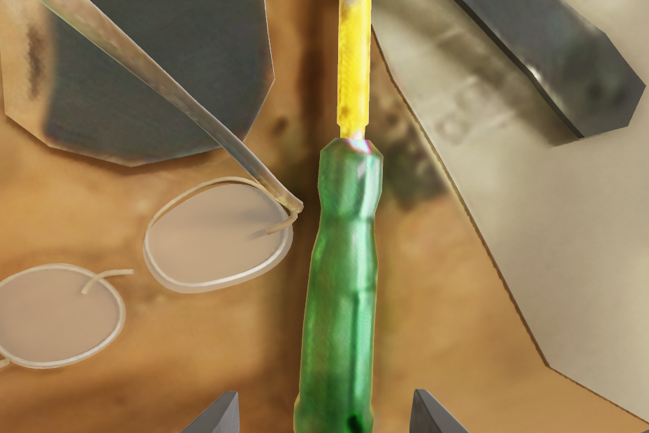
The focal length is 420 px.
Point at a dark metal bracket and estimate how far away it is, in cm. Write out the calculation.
Location: (523, 29)
Opposite edges: (506, 55), (563, 0)
Size in pixels = sqrt((563 - 506)^2 + (55 - 0)^2) = 79 px
Actual size ≈ 2.6 cm
Distance from the camera = focal length * actual size / size in pixels = 420 * 2.6 / 79 = 13.8 cm
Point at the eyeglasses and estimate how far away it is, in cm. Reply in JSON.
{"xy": [251, 233], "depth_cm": 15.6}
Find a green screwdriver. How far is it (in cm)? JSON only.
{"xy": [337, 350], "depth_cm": 13.6}
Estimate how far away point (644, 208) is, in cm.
15.8
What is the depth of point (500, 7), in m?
0.135
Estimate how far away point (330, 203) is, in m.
0.135
